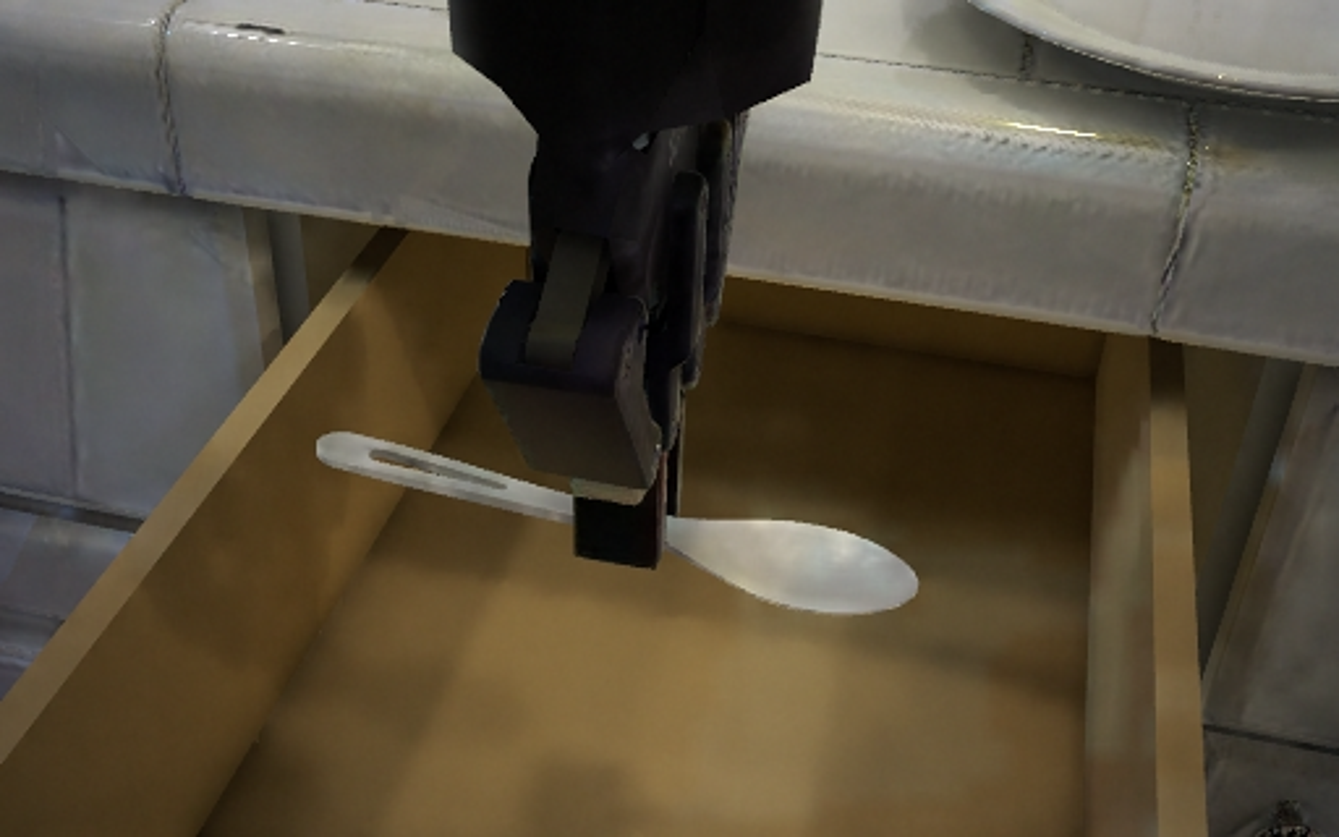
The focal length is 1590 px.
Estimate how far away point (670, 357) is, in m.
0.338
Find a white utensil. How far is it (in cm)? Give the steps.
Position in the image: (798, 568)
Edges: (664, 544), (917, 586)
Apparent span = √((917 - 664)² + (586 - 544)²) = 256 px
Actual span ≈ 6.2 cm
Depth = focal length · actual span / apparent span = 1590 · 6.2 / 256 = 38.5 cm
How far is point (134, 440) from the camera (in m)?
0.609
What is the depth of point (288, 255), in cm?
56.8
